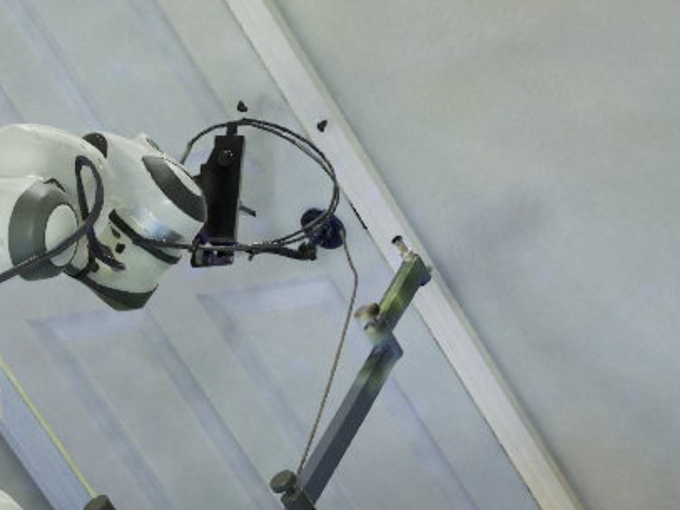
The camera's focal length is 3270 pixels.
est. distance pixel [360, 243] to pixel [97, 375] (m):
0.6
measured depth of pixel [675, 209] (m):
4.0
distance camera to pixel [598, 507] (m):
4.4
pixel [360, 243] camera depth (m):
4.3
straight-line distance pixel [14, 438] to pixel [675, 209] (m):
1.4
distance between pixel [598, 507] and pixel [413, 166] (m):
0.6
further back: pixel [14, 438] or pixel [413, 166]:
pixel [14, 438]
